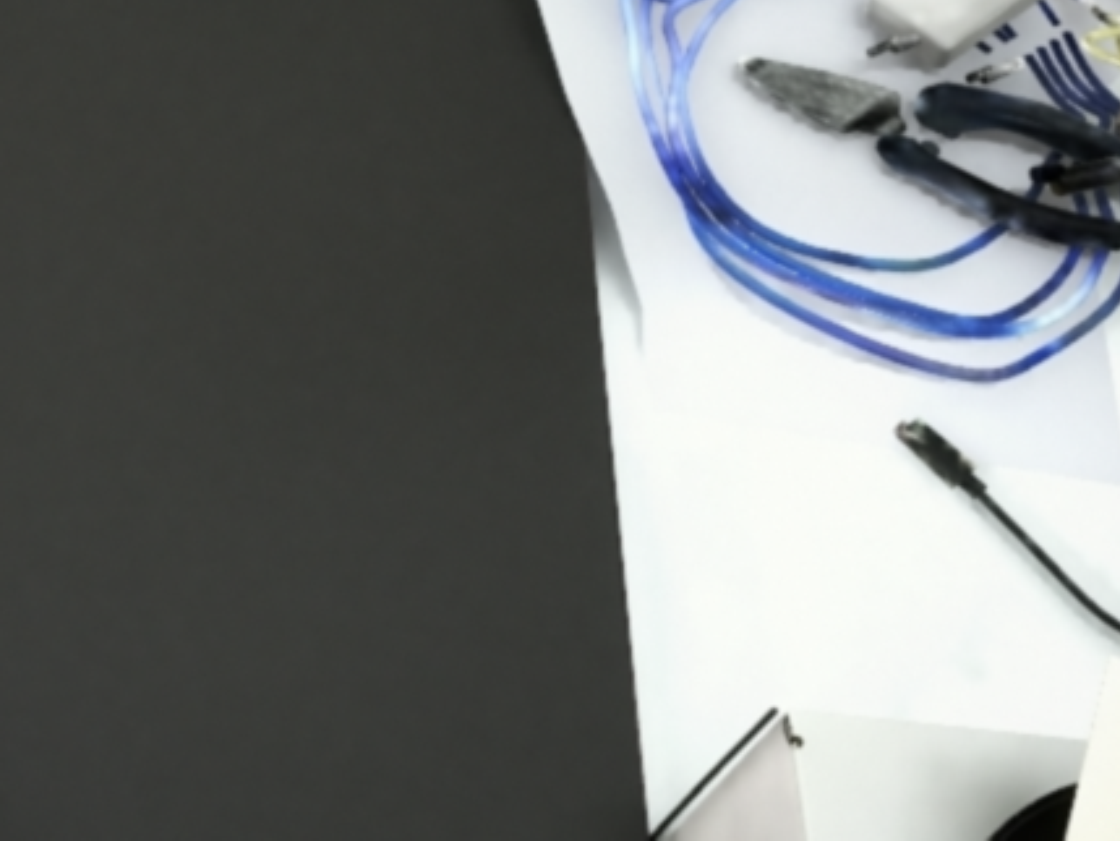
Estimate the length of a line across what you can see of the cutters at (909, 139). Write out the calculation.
Actual size: about 14.8 cm
Edges: (769, 60), (1104, 250)
Size in the image = sqrt((1104 - 769)^2 + (250 - 60)^2) = 385 px
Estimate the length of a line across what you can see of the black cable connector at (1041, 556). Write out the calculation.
Actual size: about 10.3 cm
Edges: (908, 423), (1114, 629)
Size in the image = sqrt((1114 - 908)^2 + (629 - 423)^2) = 291 px
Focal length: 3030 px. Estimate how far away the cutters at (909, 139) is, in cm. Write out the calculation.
Depth = focal length * actual size / size in the image = 3030 * 14.8 / 385 = 116.5 cm
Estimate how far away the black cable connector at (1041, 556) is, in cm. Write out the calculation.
Depth = focal length * actual size / size in the image = 3030 * 10.3 / 291 = 107.2 cm
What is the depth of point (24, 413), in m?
1.001
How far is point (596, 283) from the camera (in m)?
1.090
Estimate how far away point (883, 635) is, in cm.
107.0
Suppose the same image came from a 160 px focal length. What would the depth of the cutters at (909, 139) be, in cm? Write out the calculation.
Depth = focal length * actual size / size in the image = 160 * 14.8 / 385 = 6.2 cm
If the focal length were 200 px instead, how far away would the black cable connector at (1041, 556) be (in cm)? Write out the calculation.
Depth = focal length * actual size / size in the image = 200 * 10.3 / 291 = 7.1 cm
